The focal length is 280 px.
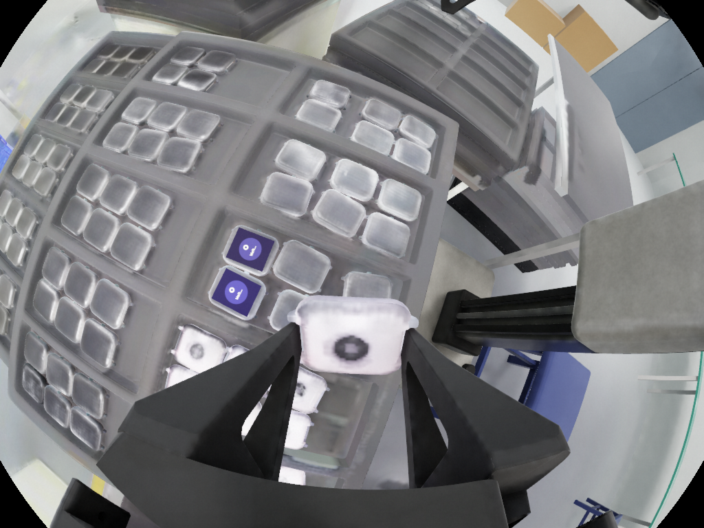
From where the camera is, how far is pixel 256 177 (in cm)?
25.3

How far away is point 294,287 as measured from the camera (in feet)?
0.800

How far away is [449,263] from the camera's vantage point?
2.647 ft

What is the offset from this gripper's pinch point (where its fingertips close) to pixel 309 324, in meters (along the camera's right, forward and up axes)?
(-0.016, -0.013, 0.007)

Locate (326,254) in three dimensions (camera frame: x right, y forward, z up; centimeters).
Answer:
(-2.3, 25.7, 0.9)

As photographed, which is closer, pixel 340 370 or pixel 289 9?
pixel 340 370

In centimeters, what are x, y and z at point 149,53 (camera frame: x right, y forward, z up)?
(-31.3, 25.8, 32.6)

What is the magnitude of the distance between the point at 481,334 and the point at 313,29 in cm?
86.7

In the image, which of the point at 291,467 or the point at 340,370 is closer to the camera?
the point at 340,370

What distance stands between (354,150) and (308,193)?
67 mm

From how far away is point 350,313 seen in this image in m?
0.098

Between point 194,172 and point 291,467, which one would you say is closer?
point 291,467

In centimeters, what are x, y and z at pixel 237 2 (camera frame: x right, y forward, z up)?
(-16.3, 24.5, 37.2)

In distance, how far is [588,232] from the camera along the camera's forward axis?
0.269 m

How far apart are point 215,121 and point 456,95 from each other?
1.466 ft

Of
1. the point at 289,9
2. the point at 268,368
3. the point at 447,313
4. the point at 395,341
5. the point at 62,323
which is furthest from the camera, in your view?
the point at 447,313

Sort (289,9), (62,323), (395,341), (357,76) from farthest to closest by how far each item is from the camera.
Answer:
(289,9) → (357,76) → (62,323) → (395,341)

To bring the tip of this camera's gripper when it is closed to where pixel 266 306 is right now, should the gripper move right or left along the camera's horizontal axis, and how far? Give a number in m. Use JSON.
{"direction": "left", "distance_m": 0.075}

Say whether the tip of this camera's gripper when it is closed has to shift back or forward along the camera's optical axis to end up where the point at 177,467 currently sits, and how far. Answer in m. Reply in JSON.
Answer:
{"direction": "back", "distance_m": 0.083}

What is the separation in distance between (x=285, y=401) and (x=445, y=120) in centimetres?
35.0

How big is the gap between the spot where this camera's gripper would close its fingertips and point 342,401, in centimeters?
15.5

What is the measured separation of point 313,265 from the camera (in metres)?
0.240

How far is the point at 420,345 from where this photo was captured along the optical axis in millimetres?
87

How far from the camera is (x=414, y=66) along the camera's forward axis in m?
0.442

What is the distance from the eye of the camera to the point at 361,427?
22.4cm

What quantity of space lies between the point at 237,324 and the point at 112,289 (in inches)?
5.22

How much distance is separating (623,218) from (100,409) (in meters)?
0.602
